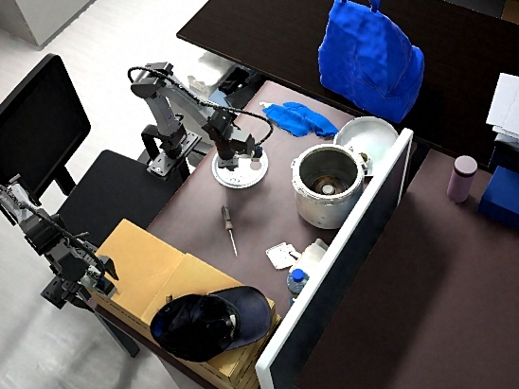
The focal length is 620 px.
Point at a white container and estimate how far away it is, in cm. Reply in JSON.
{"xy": [322, 198], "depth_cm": 178.9}
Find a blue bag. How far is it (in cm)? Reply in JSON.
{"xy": [356, 70], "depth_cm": 204.7}
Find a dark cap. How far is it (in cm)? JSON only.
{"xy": [191, 334], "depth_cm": 152.2}
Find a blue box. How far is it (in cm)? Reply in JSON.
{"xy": [513, 188], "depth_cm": 185.1}
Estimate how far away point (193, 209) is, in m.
2.04
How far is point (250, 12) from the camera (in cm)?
255.5
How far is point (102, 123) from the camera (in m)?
3.29
